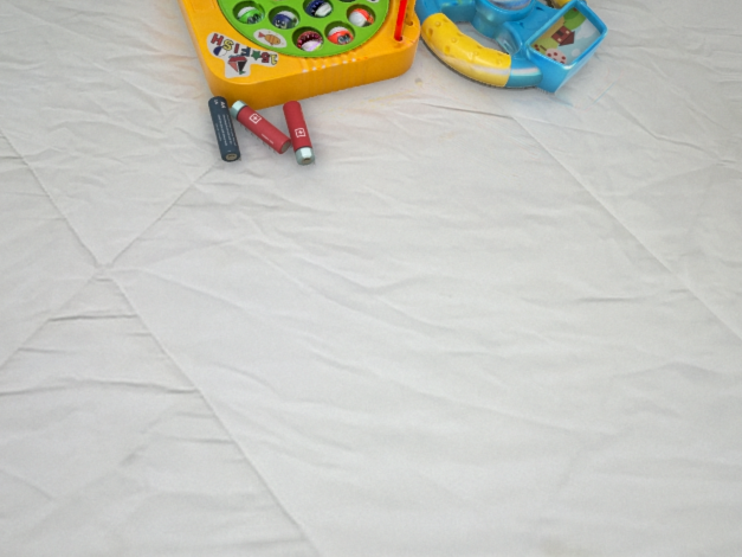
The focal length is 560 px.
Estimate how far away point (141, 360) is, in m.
0.353
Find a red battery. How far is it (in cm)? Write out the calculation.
Location: (258, 129)
Edges: (232, 105), (288, 149)
Size in pixels = √((288 - 232)² + (149 - 105)²) = 71 px
True size ≈ 5.1 cm
Distance = focal length × true size / size in pixels = 560 × 5.1 / 71 = 40.2 cm
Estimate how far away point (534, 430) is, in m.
0.372
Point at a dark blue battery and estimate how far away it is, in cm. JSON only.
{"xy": [220, 107], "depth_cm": 41.3}
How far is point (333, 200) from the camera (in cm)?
41.4
